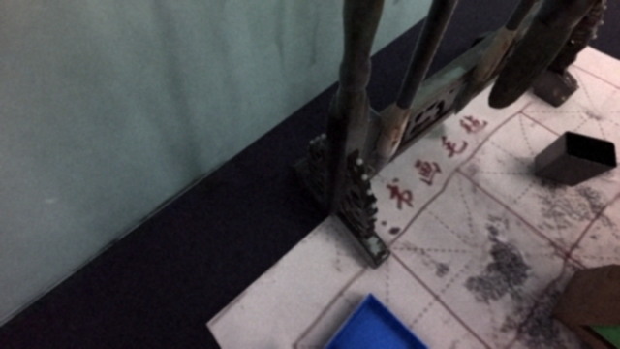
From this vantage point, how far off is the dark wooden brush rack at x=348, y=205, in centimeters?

Roughly 19.3 centimeters.

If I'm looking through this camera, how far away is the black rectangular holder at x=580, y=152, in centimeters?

23.4 centimeters, roughly.

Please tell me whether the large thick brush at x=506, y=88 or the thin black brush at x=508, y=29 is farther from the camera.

The more distant is the large thick brush.

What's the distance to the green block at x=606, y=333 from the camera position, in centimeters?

Around 17.5 centimeters.

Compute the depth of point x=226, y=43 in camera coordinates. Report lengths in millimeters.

202 millimeters from the camera.

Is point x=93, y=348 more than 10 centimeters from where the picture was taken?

Yes

